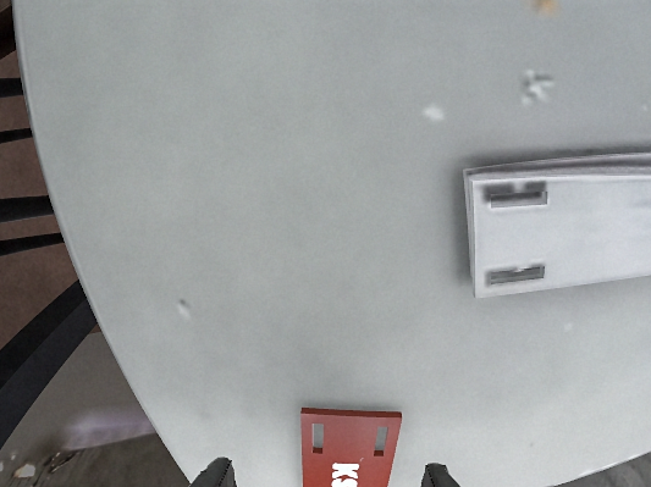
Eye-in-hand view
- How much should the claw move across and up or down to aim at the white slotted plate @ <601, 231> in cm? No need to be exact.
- Right 6 centimeters and up 6 centimeters.
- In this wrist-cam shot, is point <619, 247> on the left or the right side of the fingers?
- Right.
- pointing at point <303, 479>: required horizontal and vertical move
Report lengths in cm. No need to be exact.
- Left 1 centimeter and down 2 centimeters.
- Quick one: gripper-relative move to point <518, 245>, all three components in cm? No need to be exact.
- Right 4 centimeters, up 6 centimeters and forward 1 centimeter.
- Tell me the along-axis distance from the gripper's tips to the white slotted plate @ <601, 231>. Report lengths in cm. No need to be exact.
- About 1 centimeter.
